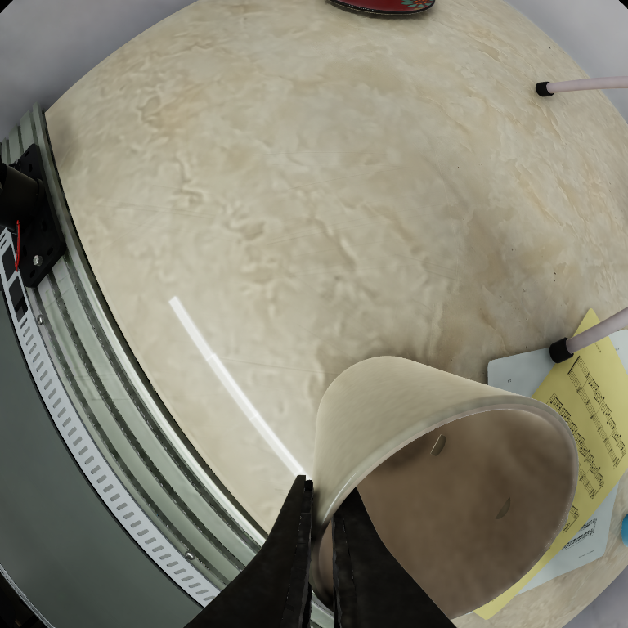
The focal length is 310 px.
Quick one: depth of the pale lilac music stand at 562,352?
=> 200 mm.
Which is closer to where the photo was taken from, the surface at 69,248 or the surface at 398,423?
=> The surface at 398,423.
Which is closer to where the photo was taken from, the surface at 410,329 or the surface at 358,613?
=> The surface at 358,613.
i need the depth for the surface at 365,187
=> 233 mm.
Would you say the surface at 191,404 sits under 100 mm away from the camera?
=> Nope.
